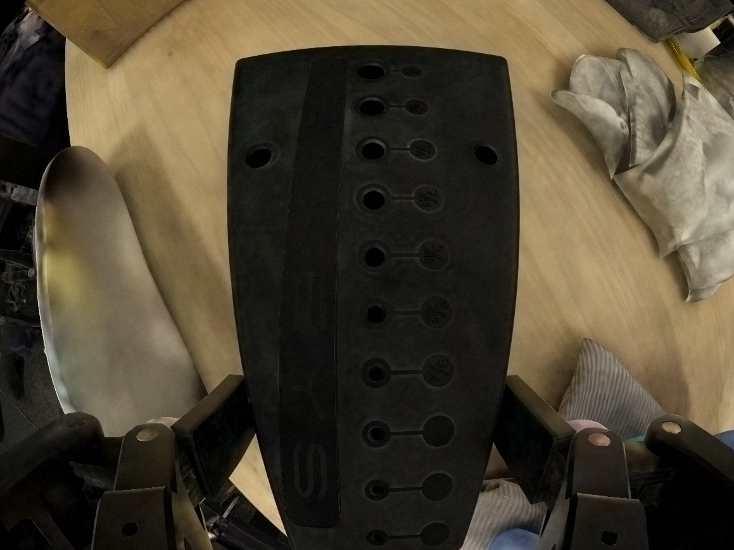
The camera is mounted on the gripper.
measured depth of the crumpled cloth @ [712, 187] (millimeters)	94
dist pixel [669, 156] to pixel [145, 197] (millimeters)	327
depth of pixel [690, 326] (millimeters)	145
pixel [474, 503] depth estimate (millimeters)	66
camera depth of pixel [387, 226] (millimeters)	88
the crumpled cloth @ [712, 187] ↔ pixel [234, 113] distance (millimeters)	258
